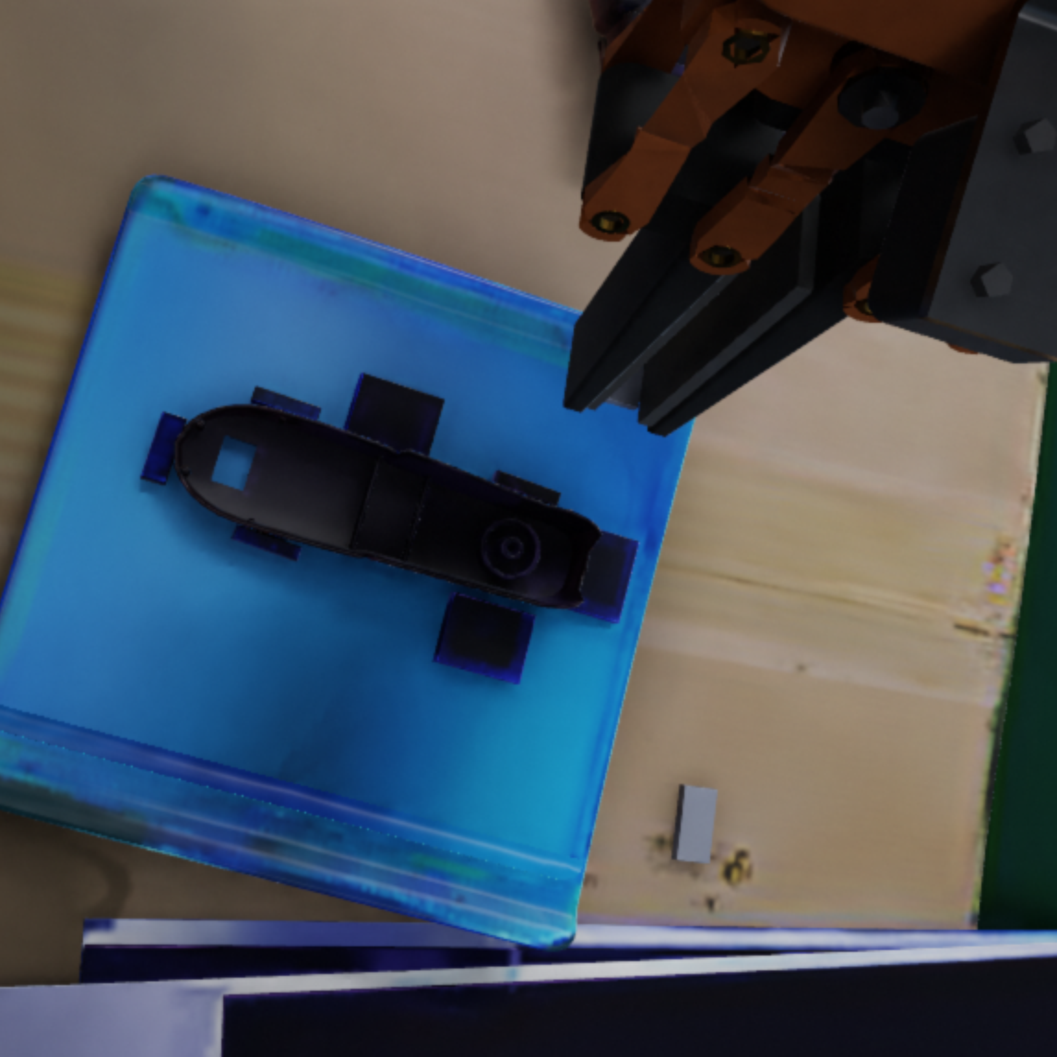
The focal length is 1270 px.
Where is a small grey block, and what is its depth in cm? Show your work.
Location: (688, 816)
Edge pixels: (690, 861), (698, 786)
Size in pixels = sqrt((698 - 690)^2 + (861 - 786)^2) = 75 px
Physical size ≈ 2.0 cm
Distance = focal length * physical size / size in pixels = 1270 * 2.0 / 75 = 33.9 cm
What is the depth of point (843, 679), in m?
0.361
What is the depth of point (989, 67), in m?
0.149
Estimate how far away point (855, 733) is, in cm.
36.0
